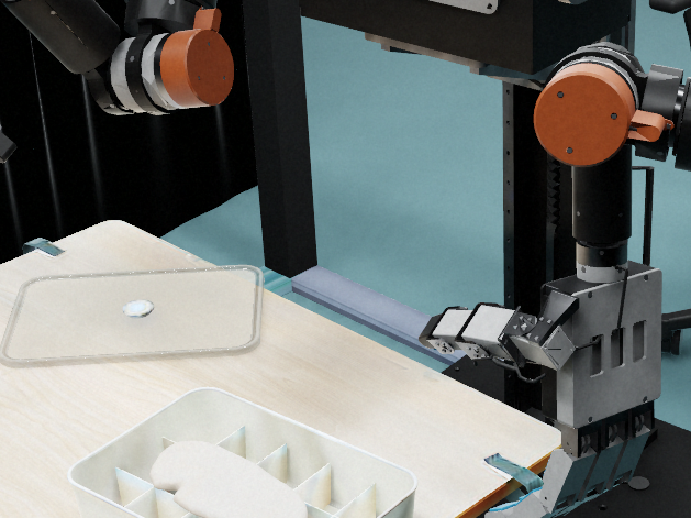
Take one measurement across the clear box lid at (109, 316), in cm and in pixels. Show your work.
Real span ≈ 30.3 cm
Opposite edges: (7, 323), (262, 308)
Apparent span = √((262 - 7)² + (323 - 308)²) = 255 px
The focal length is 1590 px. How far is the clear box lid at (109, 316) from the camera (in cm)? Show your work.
Depth = focal length × real span / apparent span = 1590 × 30.3 / 255 = 188.9 cm
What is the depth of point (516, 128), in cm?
192.0
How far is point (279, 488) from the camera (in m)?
1.502
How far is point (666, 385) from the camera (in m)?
2.959
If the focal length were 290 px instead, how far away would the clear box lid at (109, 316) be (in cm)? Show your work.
Depth = focal length × real span / apparent span = 290 × 30.3 / 255 = 34.5 cm
